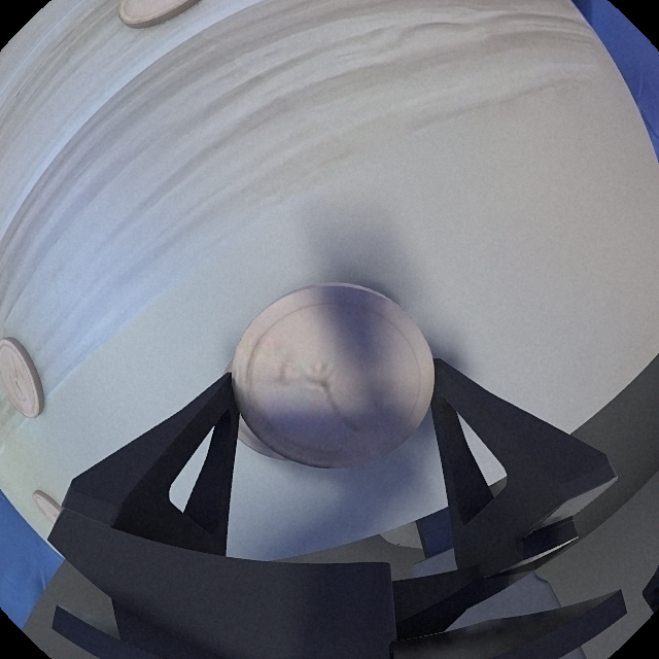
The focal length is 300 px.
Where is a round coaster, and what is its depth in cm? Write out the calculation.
Location: (290, 360)
Edge pixels: (231, 375), (434, 375)
Size in the image = 434 - 231 = 203 px
Actual size: about 7.7 cm
Depth = focal length * actual size / size in the image = 300 * 7.7 / 203 = 11.4 cm
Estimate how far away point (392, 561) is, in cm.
130.0
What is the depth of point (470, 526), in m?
0.071
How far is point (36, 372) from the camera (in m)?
0.161
